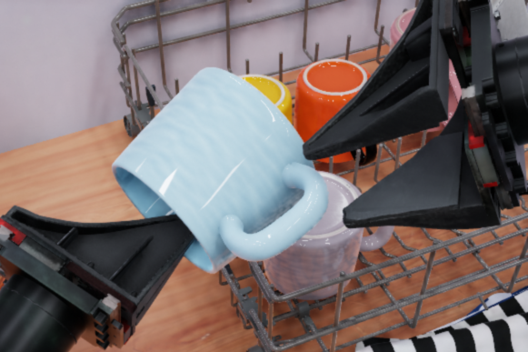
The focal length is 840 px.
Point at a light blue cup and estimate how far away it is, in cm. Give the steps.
Location: (240, 142)
Endpoints: (184, 222), (286, 118)
Apparent size = √((286 - 184)² + (222 - 118)²) = 146 px
Physical size ≈ 8.3 cm
Depth = focal length × physical size / apparent size = 840 × 8.3 / 146 = 47.8 cm
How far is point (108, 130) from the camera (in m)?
1.044
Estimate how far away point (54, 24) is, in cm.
94.0
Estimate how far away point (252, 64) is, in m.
1.103
